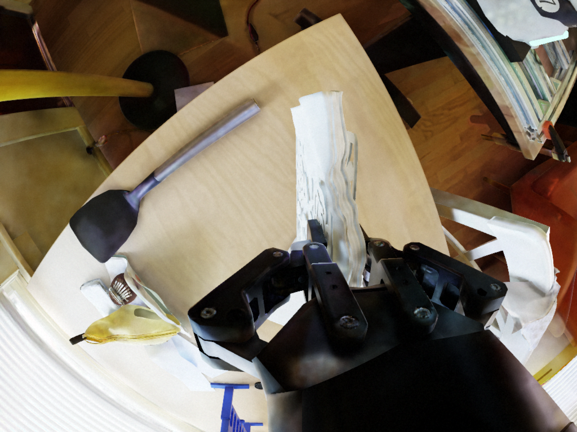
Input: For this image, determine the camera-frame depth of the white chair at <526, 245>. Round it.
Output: 0.24 m
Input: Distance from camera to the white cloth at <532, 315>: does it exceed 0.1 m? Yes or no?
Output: Yes
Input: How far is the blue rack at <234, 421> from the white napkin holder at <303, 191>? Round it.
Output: 0.61 m
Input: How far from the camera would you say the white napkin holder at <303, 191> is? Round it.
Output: 0.22 m
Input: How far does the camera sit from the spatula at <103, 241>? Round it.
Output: 0.33 m
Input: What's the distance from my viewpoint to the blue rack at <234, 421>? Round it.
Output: 0.49 m
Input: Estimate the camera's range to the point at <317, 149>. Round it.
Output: 0.12 m
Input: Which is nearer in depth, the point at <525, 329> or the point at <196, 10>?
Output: The point at <525, 329>
